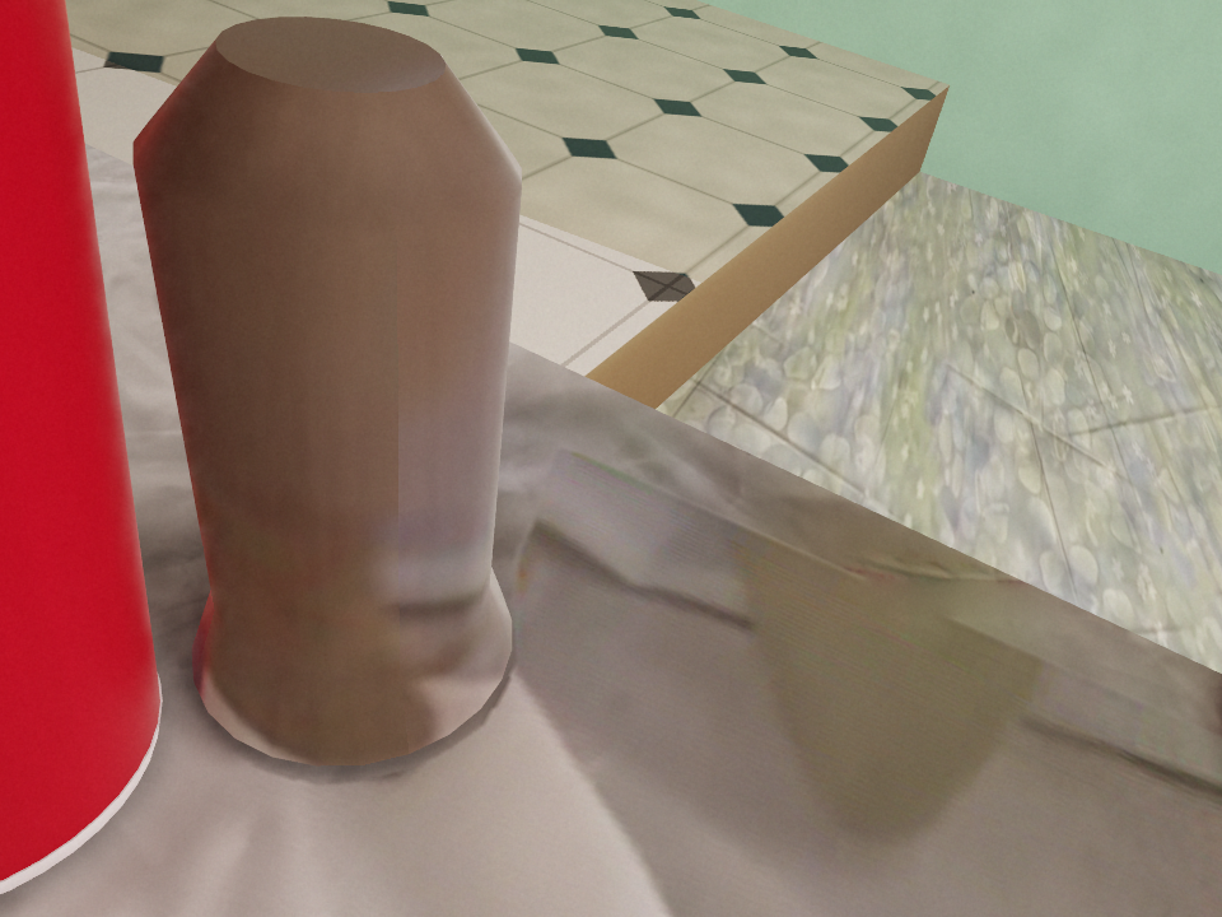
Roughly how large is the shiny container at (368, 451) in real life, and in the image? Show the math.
Real span ≈ 17.4 cm
Edges: (309, 16), (396, 756)
Span in pixels = √((396 − 309)² + (756 − 16)²) = 745 px
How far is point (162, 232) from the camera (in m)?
0.170
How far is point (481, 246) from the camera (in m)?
0.182
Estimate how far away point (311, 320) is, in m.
0.172
